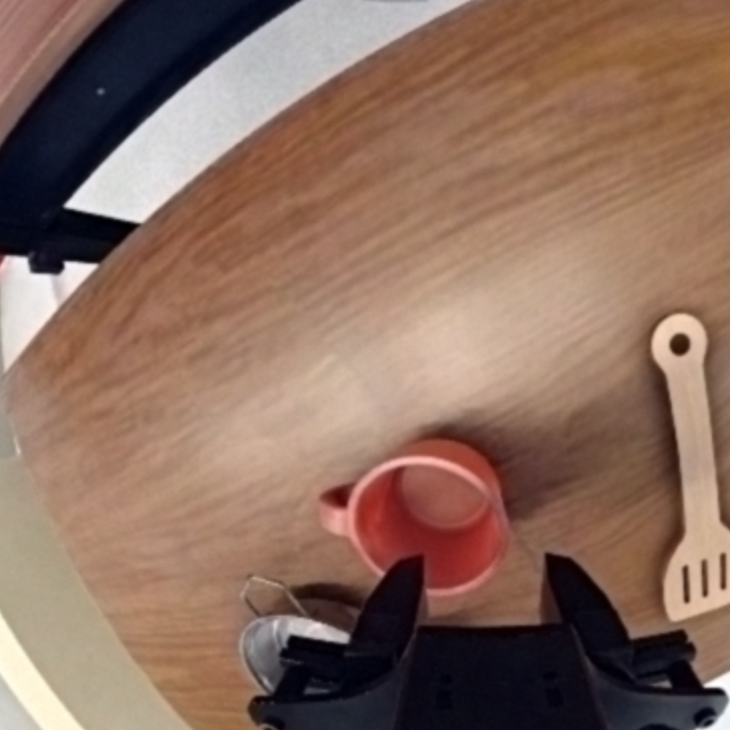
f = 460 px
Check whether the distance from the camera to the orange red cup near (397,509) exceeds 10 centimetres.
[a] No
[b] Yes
b

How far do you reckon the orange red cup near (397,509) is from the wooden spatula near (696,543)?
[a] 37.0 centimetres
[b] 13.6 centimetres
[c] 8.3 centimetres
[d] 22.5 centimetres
b

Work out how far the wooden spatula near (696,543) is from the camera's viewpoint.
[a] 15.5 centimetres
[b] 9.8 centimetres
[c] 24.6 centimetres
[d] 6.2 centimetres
a

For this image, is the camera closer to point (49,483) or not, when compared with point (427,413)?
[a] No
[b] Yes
a

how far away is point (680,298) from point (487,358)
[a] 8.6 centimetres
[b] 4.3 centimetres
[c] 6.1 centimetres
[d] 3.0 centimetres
a

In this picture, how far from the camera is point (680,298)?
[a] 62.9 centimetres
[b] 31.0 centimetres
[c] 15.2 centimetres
c

